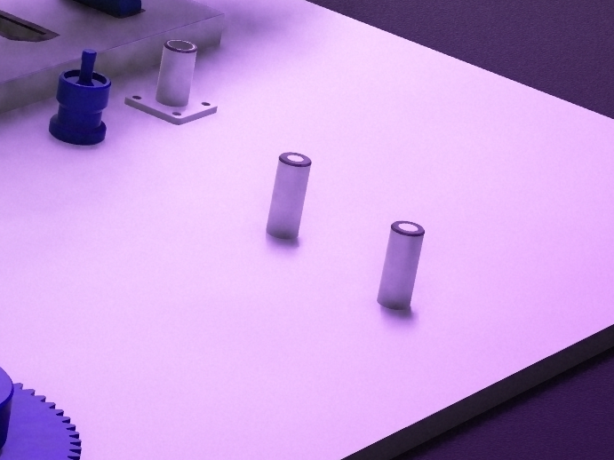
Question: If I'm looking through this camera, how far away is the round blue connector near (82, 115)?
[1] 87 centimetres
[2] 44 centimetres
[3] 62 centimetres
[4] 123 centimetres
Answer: [1]

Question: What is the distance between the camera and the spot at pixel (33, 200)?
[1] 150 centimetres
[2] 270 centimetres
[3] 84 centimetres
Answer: [3]

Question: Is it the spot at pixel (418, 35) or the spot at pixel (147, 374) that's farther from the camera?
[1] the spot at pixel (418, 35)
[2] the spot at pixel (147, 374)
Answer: [1]

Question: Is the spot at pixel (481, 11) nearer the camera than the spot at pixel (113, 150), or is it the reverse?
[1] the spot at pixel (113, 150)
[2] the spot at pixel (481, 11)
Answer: [1]

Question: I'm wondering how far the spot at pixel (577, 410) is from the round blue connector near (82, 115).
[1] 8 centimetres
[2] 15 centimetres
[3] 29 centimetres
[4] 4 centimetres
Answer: [2]

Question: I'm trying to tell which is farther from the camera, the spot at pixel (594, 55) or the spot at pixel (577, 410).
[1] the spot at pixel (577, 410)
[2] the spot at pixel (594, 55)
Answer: [2]

